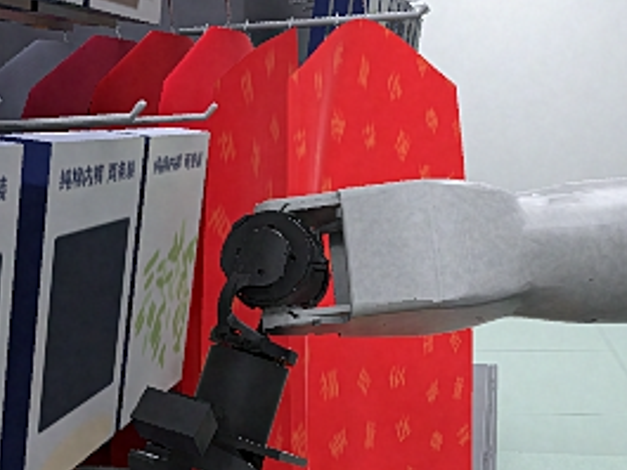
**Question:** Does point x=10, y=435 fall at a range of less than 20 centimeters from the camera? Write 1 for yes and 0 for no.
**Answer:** 0

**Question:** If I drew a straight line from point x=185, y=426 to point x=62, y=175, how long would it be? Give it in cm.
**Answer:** Around 15.8 centimeters.

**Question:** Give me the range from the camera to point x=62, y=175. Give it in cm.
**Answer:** Depth: 47.3 centimeters.

